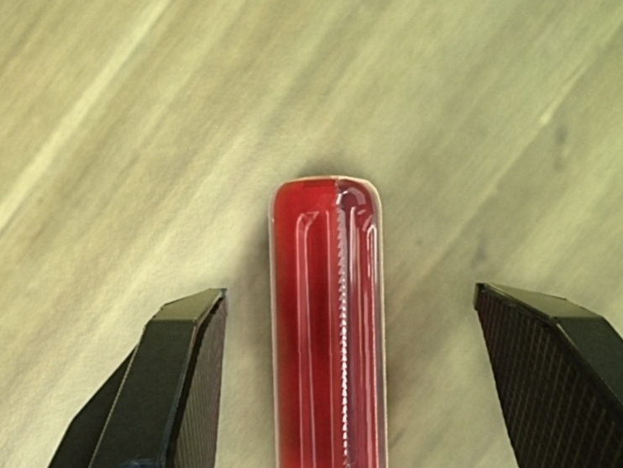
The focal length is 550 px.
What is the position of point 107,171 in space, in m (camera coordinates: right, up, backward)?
(-0.045, 0.014, -0.120)

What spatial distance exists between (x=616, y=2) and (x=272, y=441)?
0.12m

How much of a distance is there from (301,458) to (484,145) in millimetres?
76

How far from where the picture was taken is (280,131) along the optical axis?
0.12 m

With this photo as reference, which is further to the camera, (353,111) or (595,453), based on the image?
(353,111)

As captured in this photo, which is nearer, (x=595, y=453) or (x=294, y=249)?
(x=595, y=453)

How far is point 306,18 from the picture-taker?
0.399 ft

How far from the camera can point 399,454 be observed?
0.12 meters

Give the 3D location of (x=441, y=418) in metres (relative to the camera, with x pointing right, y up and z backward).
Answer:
(0.029, -0.041, -0.124)

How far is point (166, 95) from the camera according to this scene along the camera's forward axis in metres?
0.12

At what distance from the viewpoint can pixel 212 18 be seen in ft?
0.40

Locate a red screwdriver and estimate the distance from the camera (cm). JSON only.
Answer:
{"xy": [331, 377], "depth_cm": 10.0}

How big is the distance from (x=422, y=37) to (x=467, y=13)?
0.01 meters

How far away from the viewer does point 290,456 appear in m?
0.10

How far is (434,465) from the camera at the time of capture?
0.407ft

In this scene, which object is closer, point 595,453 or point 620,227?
point 595,453

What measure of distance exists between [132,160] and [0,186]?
0.03 meters

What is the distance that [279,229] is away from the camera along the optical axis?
0.10 meters
